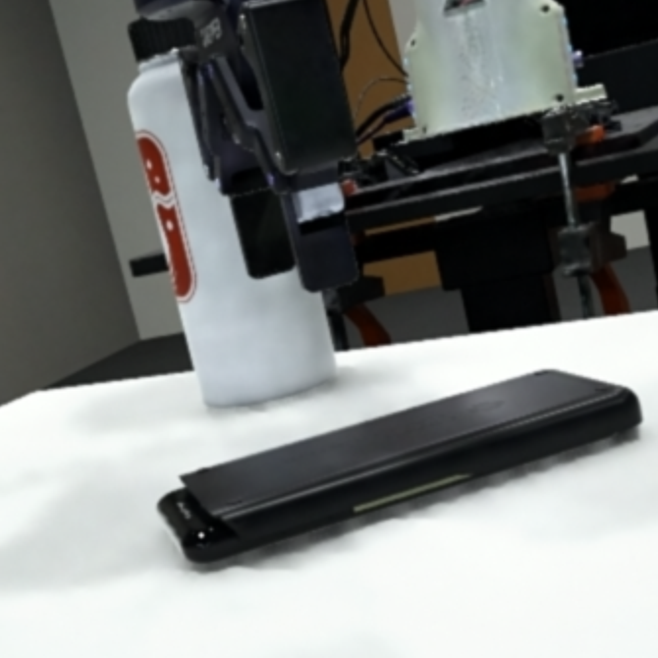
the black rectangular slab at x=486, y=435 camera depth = 48.6 cm
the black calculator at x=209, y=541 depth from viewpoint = 45.5 cm
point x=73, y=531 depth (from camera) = 55.5 cm
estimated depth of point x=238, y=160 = 52.5 cm
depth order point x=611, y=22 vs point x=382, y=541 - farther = point x=611, y=22
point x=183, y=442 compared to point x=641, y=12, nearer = point x=183, y=442
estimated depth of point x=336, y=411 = 67.9 cm
